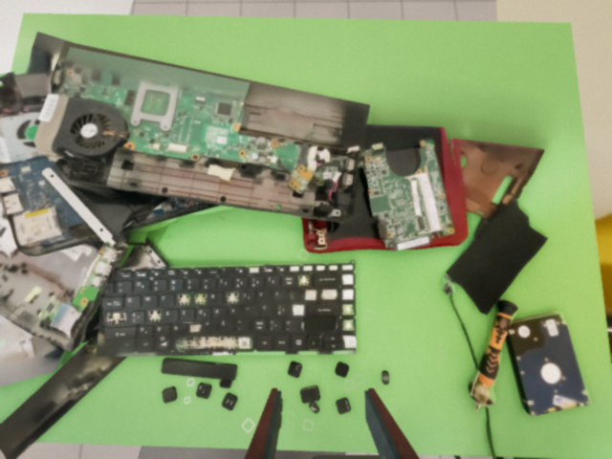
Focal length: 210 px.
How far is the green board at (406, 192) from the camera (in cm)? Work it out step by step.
Actual size ~ 12.5 cm
Edge pixels: (401, 150), (414, 247)
Size in the image = sqrt((414 - 401)**2 + (247 - 150)**2) = 98 px
Distance = focal length * actual size / size in the image = 210 * 12.5 / 98 = 26.8 cm
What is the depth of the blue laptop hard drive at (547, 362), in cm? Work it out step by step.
Actual size ~ 7.6 cm
Edge pixels: (513, 371), (576, 355)
Size in the image = sqrt((576 - 513)**2 + (371 - 355)**2) = 65 px
Distance = focal length * actual size / size in the image = 210 * 7.6 / 65 = 24.6 cm
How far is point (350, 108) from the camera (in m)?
0.266
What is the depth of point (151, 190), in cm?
22.0
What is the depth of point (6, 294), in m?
0.262
